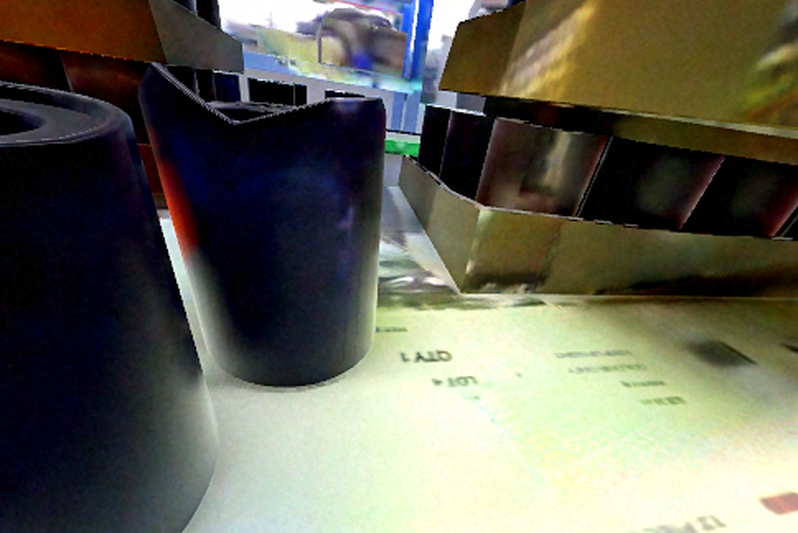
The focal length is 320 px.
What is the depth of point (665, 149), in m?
0.25
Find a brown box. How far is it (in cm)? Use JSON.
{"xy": [749, 5], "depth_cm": 13.0}
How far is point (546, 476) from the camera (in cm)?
13.3
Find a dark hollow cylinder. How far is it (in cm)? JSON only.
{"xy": [300, 198], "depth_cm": 10.8}
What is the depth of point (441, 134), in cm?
41.7
